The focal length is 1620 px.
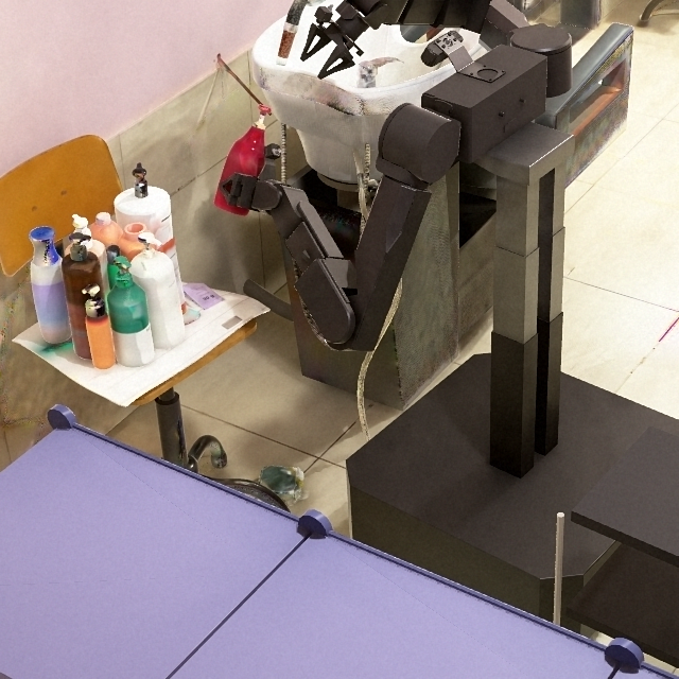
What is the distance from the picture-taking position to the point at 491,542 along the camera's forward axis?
10.815 feet

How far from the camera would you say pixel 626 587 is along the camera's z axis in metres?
2.716

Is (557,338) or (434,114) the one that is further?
(557,338)

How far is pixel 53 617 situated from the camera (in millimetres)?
1827

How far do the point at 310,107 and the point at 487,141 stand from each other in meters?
0.656

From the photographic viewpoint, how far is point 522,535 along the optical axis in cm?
331.1

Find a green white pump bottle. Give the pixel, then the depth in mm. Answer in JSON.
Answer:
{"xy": [127, 347], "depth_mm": 3266}

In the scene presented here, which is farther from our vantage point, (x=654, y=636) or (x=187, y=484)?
(x=654, y=636)

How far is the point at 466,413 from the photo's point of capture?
364.7cm

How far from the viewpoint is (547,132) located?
10.230 feet

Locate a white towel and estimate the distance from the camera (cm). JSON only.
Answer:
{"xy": [202, 323], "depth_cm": 341.7}

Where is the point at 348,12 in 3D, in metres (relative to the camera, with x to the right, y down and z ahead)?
(0.018, -0.660, 3.276)

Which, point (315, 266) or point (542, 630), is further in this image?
point (315, 266)

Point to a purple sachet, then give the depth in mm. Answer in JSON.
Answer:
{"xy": [201, 292], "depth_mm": 3505}

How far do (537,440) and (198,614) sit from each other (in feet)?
5.853

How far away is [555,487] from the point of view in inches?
134.91

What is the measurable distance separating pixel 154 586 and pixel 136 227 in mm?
1589

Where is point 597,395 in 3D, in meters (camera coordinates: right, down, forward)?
(0.585, 0.126, 3.680)

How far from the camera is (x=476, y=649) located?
1760 millimetres

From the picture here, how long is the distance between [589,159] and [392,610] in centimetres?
261.4
